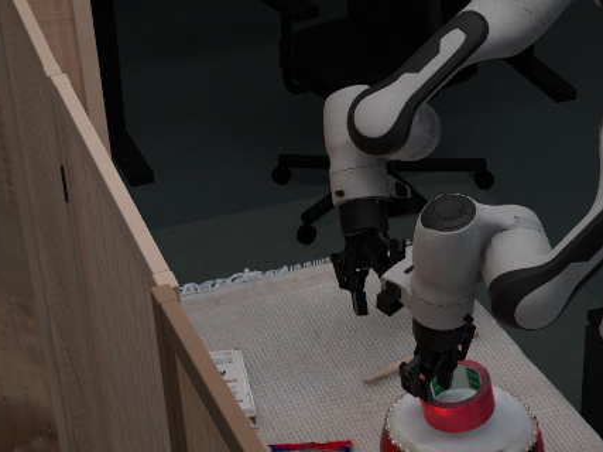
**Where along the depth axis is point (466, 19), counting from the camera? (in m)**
around 2.39 m

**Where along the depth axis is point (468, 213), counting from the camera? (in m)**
around 2.10 m

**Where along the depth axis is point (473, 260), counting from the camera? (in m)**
around 2.13 m

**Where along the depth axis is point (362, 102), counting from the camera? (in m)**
around 2.42 m

